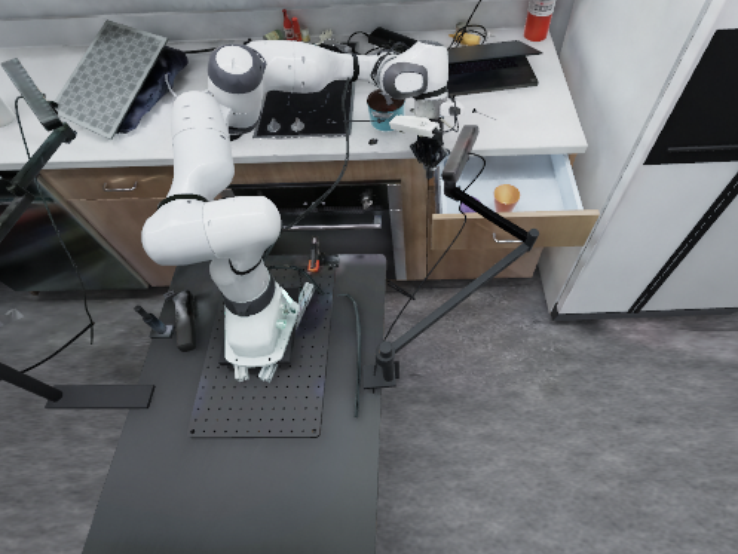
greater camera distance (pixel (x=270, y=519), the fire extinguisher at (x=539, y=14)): The fire extinguisher at (x=539, y=14).
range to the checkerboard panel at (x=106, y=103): 149 centimeters.
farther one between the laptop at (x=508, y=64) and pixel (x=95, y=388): The laptop at (x=508, y=64).
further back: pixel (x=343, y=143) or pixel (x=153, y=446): Pixel (x=343, y=143).
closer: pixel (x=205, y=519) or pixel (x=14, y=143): Pixel (x=205, y=519).
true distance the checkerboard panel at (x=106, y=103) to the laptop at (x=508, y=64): 130 centimeters.
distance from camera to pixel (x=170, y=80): 154 centimeters.
